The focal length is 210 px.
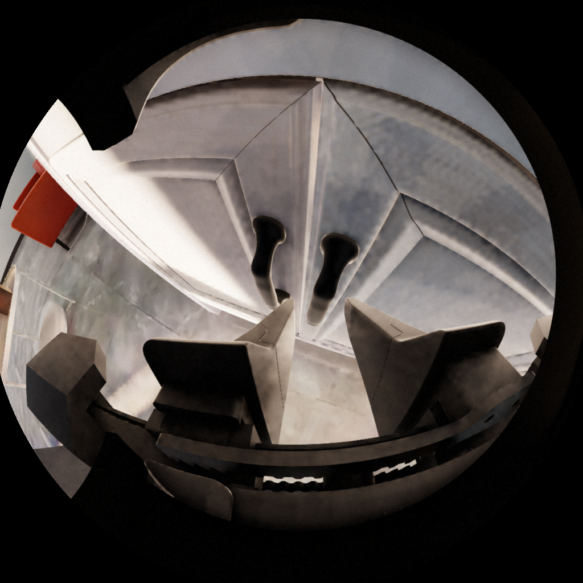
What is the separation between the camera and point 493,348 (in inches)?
1.51

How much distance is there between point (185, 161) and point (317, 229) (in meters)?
0.07

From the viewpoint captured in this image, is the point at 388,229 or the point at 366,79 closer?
the point at 366,79

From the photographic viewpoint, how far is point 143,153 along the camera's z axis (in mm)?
72

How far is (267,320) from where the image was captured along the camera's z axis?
81 mm

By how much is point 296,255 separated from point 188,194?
0.270ft

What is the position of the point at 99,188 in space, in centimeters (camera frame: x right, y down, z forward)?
(-19.7, -10.6, 13.1)

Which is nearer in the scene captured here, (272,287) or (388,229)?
(388,229)

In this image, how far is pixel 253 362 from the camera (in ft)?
0.14

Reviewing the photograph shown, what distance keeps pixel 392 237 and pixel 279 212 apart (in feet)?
0.17

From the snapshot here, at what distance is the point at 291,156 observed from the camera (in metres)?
0.06

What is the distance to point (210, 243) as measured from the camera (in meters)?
0.18

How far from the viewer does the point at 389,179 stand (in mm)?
54

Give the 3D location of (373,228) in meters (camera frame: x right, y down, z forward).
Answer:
(0.033, -0.025, 0.077)

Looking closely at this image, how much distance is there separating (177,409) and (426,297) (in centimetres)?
14.3

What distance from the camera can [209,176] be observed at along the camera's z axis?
0.288 ft

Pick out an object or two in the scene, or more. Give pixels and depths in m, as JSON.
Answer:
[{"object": "pale round disc", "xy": [57, 325], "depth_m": 0.617}]

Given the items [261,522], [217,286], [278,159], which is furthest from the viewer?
[217,286]
